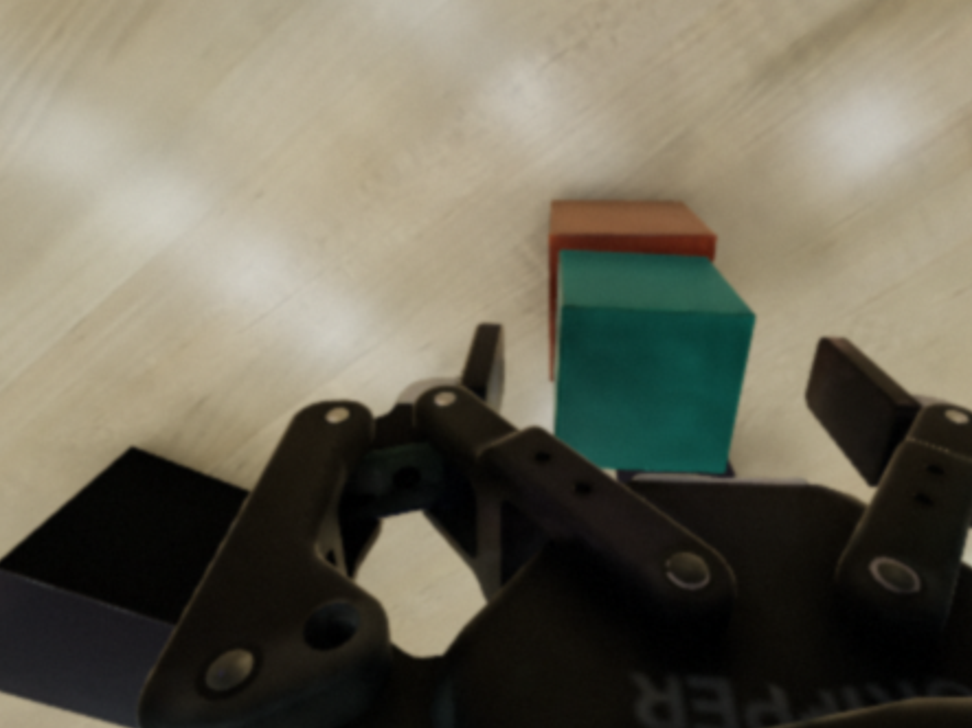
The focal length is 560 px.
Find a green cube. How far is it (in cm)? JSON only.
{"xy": [643, 312], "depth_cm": 12.7}
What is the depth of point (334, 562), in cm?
8.6
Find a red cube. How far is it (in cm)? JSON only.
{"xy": [687, 235], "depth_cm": 16.6}
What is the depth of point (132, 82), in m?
0.193
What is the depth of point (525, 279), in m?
0.223
